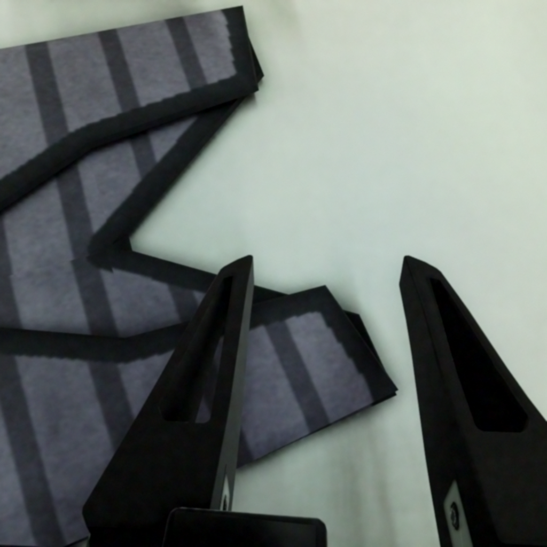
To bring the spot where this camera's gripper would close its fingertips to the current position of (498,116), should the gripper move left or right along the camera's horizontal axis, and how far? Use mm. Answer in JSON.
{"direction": "right", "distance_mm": 80}

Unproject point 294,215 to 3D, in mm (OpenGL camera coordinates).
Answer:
(8, 21, -180)

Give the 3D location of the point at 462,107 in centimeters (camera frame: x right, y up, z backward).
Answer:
(7.8, 6.9, -20.3)

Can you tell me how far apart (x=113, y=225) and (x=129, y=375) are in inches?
2.00

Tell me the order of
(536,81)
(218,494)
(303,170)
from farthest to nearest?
1. (536,81)
2. (303,170)
3. (218,494)

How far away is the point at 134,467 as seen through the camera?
71 millimetres

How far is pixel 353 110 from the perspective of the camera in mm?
197

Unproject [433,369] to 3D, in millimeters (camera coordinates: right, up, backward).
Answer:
(30, -18, -91)

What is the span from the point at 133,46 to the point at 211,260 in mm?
86

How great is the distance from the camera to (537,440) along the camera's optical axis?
0.074m

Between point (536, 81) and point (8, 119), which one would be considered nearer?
point (8, 119)

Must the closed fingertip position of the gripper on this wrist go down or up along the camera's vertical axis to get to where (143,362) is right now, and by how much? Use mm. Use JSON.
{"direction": "down", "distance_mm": 26}

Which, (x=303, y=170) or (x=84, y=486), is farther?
(x=303, y=170)

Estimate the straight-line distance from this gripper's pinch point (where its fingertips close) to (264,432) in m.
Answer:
0.055

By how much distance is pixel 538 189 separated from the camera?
7.70 inches

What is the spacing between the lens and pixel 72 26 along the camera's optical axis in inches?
7.59

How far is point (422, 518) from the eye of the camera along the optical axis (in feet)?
0.505

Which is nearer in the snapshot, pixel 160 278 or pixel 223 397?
pixel 223 397

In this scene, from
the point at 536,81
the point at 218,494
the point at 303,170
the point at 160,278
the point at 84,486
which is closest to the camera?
the point at 218,494

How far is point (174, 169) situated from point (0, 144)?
5.7 cm

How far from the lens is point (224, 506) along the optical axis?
0.254 ft

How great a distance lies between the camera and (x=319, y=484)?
153 millimetres

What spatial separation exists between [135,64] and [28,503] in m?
0.148

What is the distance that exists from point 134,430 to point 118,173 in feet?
0.381

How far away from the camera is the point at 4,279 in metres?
0.155

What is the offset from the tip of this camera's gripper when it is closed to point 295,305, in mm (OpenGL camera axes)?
(-7, -10, -34)

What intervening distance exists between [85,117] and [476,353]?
147 millimetres
